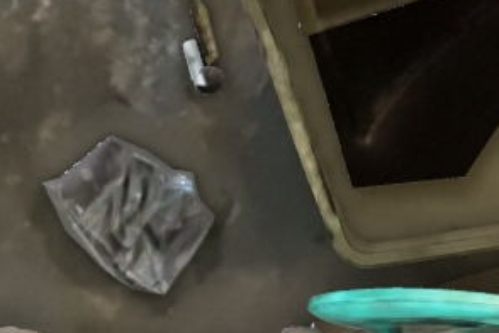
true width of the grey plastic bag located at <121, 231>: 0.24 meters
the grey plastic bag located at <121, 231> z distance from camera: 4.49 meters
